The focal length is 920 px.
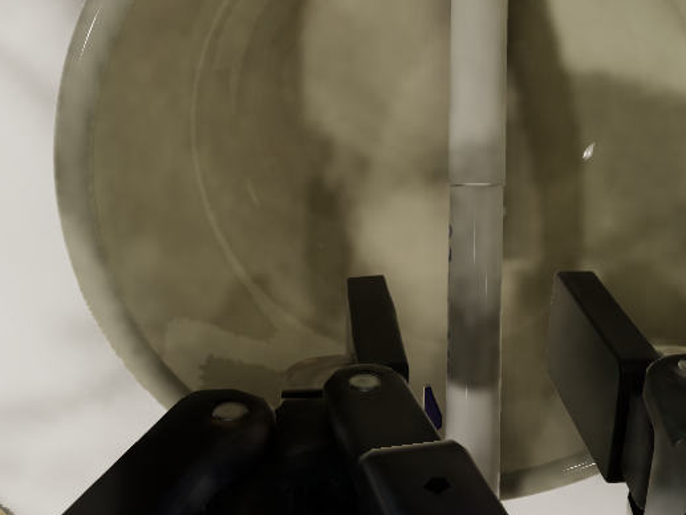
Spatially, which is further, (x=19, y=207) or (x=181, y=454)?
(x=19, y=207)

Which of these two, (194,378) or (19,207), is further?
(19,207)

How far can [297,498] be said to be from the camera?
0.396 feet

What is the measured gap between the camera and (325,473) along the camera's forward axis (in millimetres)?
121

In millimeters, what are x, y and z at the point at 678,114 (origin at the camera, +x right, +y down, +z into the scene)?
(67, -29, 185)

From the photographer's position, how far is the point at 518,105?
0.198 m

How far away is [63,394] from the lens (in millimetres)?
237

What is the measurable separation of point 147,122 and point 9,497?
0.139 metres

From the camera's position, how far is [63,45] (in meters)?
0.194

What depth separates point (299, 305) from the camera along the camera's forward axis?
20.0 cm

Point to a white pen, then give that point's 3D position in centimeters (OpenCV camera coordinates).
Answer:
(473,323), at (2.4, 1.2, 16.6)

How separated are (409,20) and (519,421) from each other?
0.278 feet

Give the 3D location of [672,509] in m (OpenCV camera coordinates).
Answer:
(0.040, 0.031, 0.112)

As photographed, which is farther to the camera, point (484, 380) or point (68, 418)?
point (68, 418)

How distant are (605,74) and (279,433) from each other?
112 mm

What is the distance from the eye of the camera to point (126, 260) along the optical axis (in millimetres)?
157

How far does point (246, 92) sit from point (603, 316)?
0.280ft

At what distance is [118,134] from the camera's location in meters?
0.151
